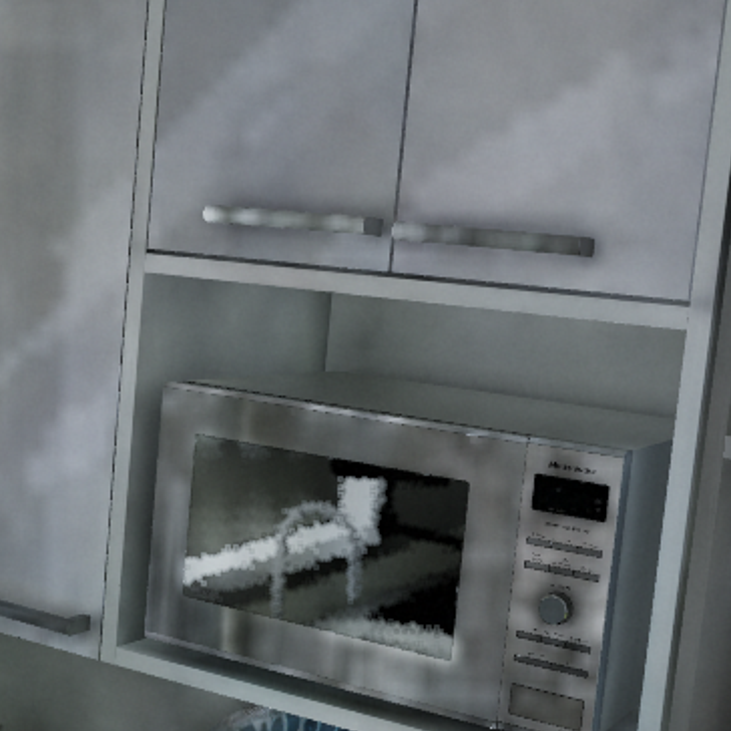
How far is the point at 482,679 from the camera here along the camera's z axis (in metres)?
1.214

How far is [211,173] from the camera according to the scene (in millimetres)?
1327

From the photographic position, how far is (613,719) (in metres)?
1.235

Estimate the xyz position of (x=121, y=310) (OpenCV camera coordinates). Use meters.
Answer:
(-0.244, -0.055, 1.384)

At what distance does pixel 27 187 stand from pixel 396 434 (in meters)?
0.491

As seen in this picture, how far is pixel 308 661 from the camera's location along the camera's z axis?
4.263 ft

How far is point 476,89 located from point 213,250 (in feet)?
0.996

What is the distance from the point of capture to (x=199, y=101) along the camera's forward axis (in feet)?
4.370

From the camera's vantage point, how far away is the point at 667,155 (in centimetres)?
111.5

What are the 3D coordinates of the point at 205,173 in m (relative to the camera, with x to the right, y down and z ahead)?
(-0.153, -0.183, 1.331)

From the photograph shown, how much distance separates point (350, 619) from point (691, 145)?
20.57 inches

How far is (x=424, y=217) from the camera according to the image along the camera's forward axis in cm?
122.0

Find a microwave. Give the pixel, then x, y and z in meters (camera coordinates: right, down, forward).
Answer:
[406,493], at (0.037, 0.116, 1.244)

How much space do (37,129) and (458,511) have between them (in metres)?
0.600

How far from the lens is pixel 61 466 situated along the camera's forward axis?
4.684ft
